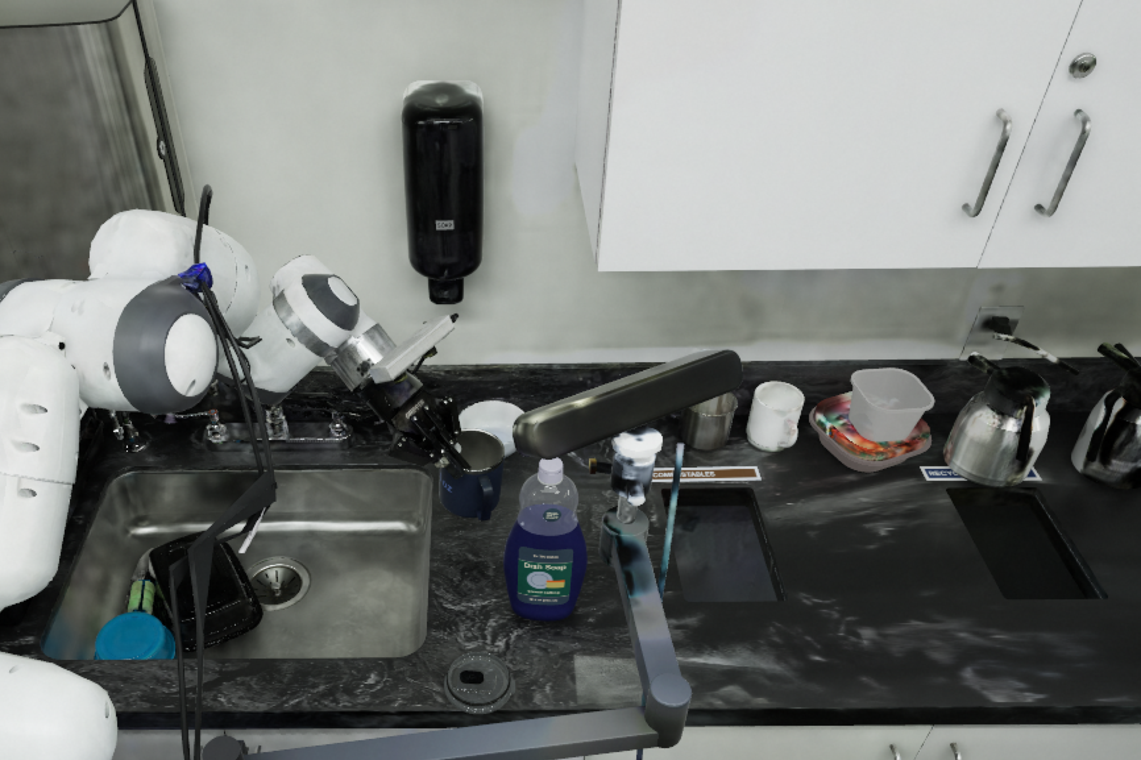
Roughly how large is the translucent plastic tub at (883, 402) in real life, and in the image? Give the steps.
Real size ≈ 12.2 cm
Opposite edges: (891, 367), (891, 441)
Size in the image = 441 − 367 = 74 px
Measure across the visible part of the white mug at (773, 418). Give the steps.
Real size ≈ 11.6 cm
Opposite edges: (767, 451), (781, 381)
Size in the image = √((781 − 767)² + (451 − 381)²) = 71 px
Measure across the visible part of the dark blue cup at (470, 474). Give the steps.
Real size ≈ 12.9 cm
Opposite edges: (465, 517), (477, 428)
Size in the image = √((477 − 465)² + (517 − 428)²) = 90 px
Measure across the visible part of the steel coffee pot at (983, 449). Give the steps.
Real size ≈ 18.8 cm
Opposite edges: (983, 485), (1015, 366)
Size in the image = √((1015 − 983)² + (485 − 366)²) = 123 px
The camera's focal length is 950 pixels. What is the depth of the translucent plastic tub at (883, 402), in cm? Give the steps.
Depth = focal length × real size ÷ size in the image = 950 × 12.2 ÷ 74 = 156.6 cm
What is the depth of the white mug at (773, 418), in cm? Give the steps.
Depth = focal length × real size ÷ size in the image = 950 × 11.6 ÷ 71 = 155.2 cm
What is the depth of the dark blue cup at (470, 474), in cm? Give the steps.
Depth = focal length × real size ÷ size in the image = 950 × 12.9 ÷ 90 = 136.2 cm
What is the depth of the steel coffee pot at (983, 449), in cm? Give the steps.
Depth = focal length × real size ÷ size in the image = 950 × 18.8 ÷ 123 = 145.2 cm
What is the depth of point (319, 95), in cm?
129.1
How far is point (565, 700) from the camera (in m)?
1.223
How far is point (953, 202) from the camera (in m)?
1.048
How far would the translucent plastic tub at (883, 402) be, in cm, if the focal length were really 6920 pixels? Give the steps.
Depth = focal length × real size ÷ size in the image = 6920 × 12.2 ÷ 74 = 1140.9 cm
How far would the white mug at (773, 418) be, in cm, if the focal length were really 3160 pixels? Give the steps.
Depth = focal length × real size ÷ size in the image = 3160 × 11.6 ÷ 71 = 516.3 cm
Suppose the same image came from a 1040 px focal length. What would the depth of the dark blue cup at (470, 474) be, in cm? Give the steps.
Depth = focal length × real size ÷ size in the image = 1040 × 12.9 ÷ 90 = 149.1 cm
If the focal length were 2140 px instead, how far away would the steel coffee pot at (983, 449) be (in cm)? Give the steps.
Depth = focal length × real size ÷ size in the image = 2140 × 18.8 ÷ 123 = 327.1 cm
